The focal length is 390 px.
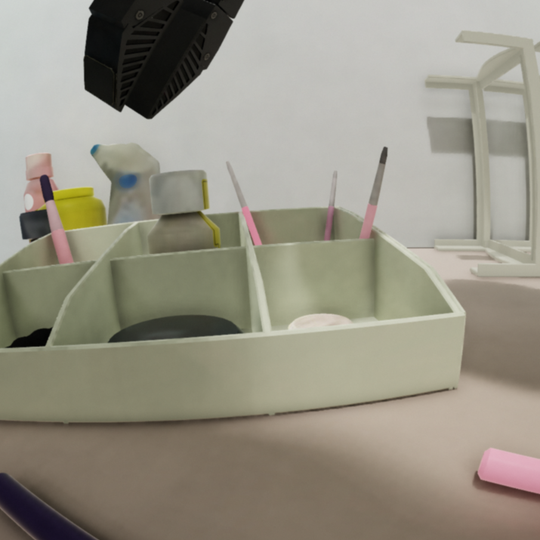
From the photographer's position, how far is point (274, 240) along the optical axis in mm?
286

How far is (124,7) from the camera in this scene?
0.433 feet

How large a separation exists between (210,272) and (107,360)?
92mm

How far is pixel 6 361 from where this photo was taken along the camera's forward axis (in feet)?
0.374

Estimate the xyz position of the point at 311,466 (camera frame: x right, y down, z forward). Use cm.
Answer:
(1.3, 5.5, 10.1)

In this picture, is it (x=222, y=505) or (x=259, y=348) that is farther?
(x=259, y=348)

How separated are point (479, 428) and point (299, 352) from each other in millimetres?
67

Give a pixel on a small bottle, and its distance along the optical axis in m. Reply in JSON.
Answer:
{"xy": [174, 194], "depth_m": 0.216}

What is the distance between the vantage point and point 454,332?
13.1 centimetres

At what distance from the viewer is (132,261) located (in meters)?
0.197

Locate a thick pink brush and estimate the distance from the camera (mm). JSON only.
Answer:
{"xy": [47, 195], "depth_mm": 257}

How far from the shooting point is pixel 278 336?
123 millimetres

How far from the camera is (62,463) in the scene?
99 mm

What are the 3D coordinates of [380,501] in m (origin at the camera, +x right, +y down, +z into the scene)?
(0.029, 0.058, 0.084)

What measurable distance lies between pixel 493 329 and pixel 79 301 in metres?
0.210

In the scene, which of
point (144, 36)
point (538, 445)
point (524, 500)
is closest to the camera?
point (524, 500)

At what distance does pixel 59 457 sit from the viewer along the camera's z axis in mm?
101

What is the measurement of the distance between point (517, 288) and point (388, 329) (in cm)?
21.5

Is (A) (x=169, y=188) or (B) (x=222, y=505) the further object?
(A) (x=169, y=188)
